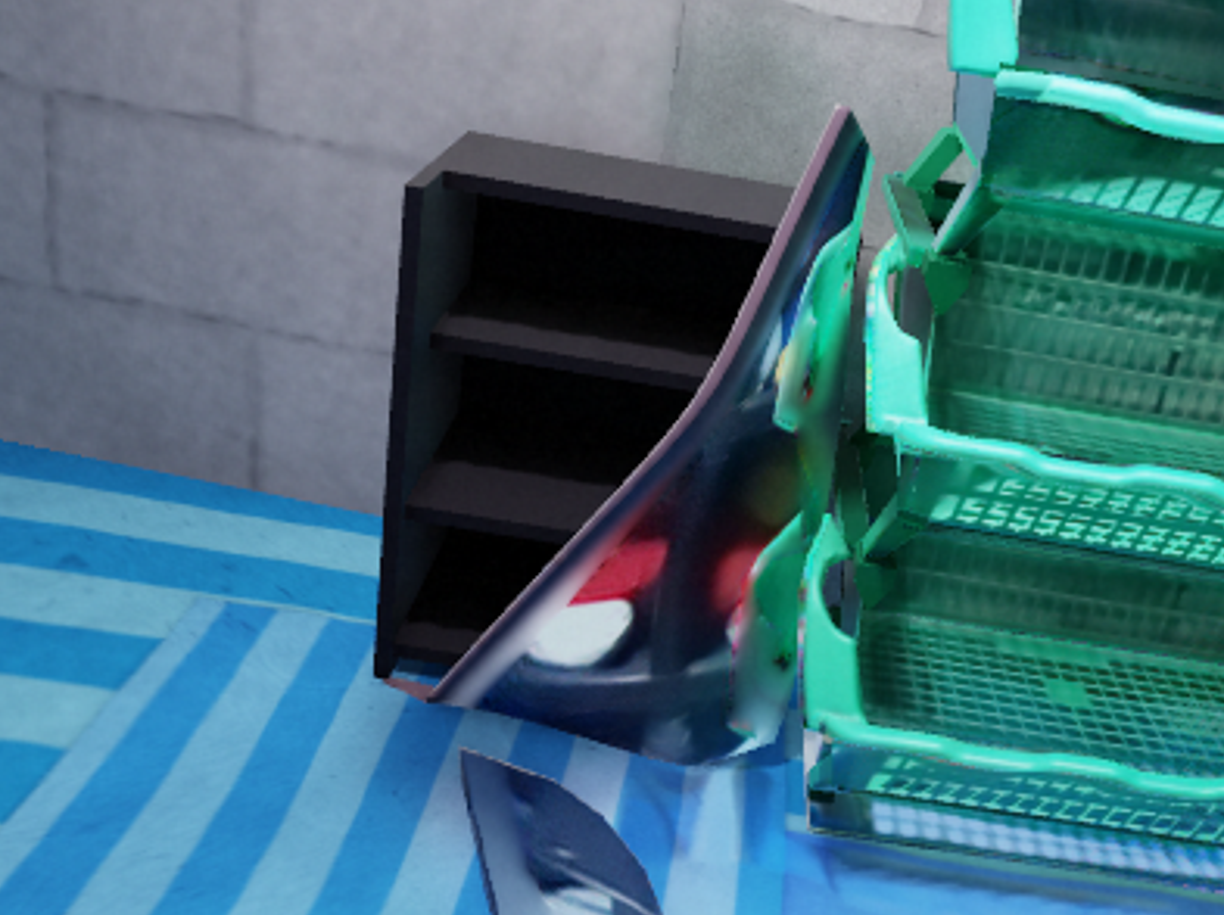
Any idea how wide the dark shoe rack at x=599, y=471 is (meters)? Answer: Maybe 0.354 meters.
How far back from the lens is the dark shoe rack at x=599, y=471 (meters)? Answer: Somewhere near 1.155 meters.
